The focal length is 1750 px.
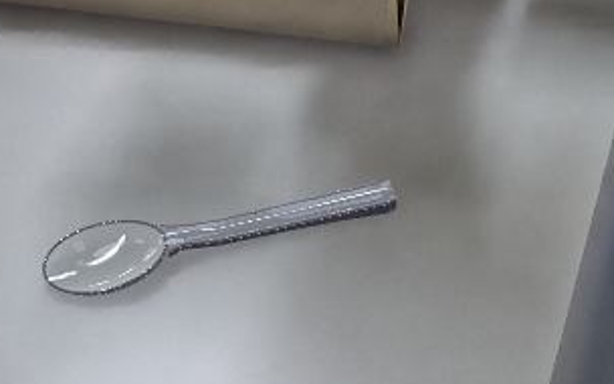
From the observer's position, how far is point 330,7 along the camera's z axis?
63.3 cm

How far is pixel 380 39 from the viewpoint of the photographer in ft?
2.103

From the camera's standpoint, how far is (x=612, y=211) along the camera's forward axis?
0.582m

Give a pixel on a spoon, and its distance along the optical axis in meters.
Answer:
(132, 253), 0.554 meters

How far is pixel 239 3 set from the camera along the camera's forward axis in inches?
25.13

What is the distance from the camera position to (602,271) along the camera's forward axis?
1.838ft

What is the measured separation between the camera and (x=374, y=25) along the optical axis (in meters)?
0.637
